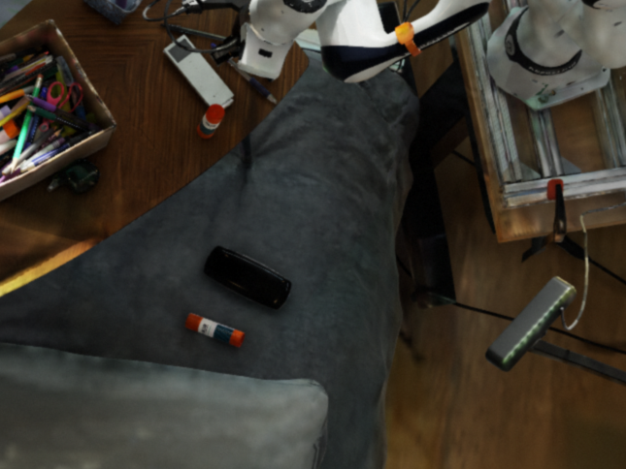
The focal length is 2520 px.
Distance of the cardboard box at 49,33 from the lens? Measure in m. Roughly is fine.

Roughly 4.0 metres from the viewpoint.

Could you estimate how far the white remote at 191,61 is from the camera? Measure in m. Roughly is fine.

Estimated at 4.1 metres.

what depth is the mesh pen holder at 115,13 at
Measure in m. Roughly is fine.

Somewhere near 4.0 metres.

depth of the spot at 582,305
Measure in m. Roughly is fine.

Maybe 3.9 metres.

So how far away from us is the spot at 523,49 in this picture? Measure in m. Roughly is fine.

Close to 4.2 metres.

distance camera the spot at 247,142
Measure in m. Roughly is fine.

It's roughly 4.5 metres from the lens.

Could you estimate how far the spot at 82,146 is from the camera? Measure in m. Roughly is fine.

It's 3.9 metres away.

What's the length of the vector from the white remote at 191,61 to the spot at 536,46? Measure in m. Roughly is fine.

That's roughly 0.6 metres.

